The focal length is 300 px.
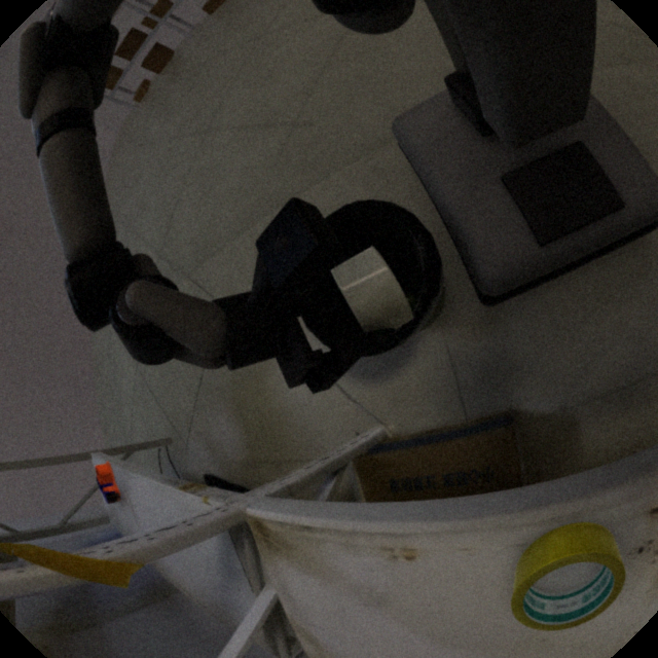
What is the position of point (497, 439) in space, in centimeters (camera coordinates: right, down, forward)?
(30.3, 19.9, 45.5)

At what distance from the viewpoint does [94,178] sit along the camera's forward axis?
0.17 metres

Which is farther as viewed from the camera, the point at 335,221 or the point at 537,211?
the point at 335,221

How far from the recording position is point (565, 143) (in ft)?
1.15

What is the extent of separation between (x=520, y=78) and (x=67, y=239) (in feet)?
1.53

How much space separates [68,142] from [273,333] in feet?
0.81

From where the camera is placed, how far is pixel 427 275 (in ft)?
1.47

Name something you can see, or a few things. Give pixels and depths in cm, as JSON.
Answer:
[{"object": "yellow tape roll", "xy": [541, 562], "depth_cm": 12.9}]

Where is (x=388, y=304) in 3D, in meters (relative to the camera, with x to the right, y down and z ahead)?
(0.049, -0.020, 0.244)

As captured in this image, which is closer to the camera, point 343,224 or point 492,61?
point 492,61

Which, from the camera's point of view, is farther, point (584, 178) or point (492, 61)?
point (584, 178)

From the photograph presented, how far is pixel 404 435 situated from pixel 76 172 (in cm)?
79.5

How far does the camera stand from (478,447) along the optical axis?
0.47 meters

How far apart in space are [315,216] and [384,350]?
36.4 cm

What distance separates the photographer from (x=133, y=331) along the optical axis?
0.17m

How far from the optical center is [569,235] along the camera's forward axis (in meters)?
0.37

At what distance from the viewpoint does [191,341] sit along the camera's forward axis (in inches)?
7.39

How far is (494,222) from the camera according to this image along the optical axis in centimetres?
44.7
